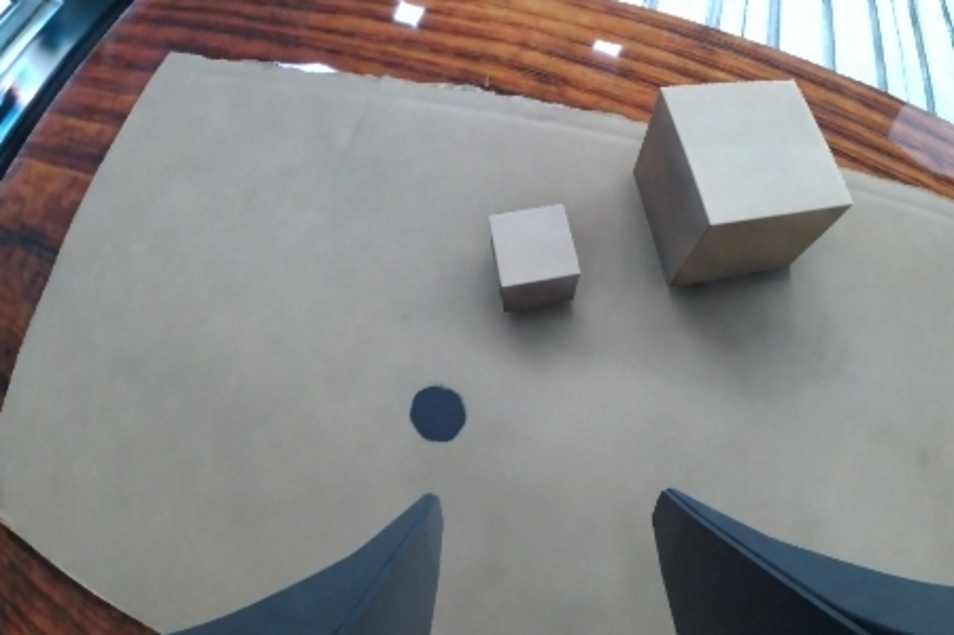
How much farther forward along the gripper's pointing direction is pixel (538, 39) than the fingertips? Roughly is fine.
Approximately 10 inches.
Where is the large block at (738, 215) relative to my fingertips, in my own frame? Roughly is fine.
3 inches to the right, 1 inch up and 3 inches forward to get there.
In order to align with pixel (748, 430), should the arm translate left or right?
Going by the photo, right.
